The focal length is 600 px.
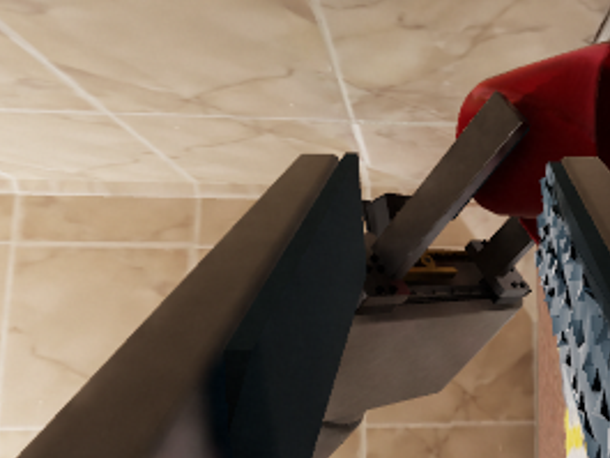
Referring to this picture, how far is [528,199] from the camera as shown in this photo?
23.7cm

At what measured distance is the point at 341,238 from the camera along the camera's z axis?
0.255 ft

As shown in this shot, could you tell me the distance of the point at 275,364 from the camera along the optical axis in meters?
0.05

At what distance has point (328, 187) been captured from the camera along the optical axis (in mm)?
77

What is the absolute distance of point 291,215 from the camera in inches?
2.75

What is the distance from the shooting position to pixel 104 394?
0.04 meters

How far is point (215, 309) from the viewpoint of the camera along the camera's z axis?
0.168 ft

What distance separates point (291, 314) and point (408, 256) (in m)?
0.21

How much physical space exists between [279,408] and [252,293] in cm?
1.0

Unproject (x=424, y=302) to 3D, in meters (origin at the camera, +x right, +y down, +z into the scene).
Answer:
(0.059, 0.036, 0.289)

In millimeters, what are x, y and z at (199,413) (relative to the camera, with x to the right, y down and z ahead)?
(-7, 13, 43)

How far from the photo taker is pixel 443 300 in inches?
11.65

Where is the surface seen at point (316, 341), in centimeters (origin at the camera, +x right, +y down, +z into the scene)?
(0.1, 1.2, 6.4)

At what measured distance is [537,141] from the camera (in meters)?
0.22

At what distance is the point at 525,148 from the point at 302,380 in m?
0.19
